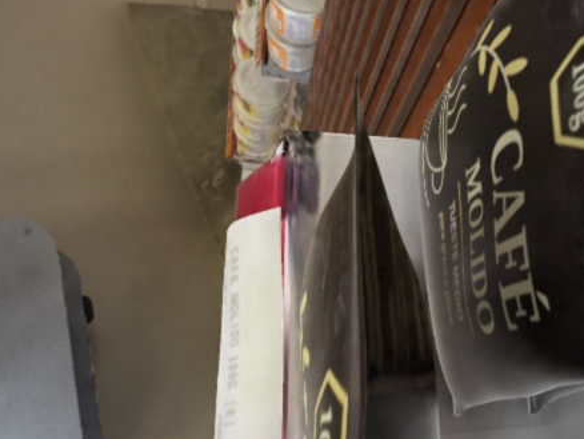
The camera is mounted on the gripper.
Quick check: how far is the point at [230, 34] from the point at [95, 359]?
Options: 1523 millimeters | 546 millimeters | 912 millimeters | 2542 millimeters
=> 912 millimeters
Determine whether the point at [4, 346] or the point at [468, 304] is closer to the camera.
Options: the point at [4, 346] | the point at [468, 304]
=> the point at [468, 304]
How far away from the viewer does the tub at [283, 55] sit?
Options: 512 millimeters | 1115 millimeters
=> 1115 millimeters
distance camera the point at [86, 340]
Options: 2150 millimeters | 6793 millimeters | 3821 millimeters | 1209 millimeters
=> 1209 millimeters
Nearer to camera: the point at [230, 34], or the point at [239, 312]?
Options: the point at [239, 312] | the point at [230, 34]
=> the point at [239, 312]
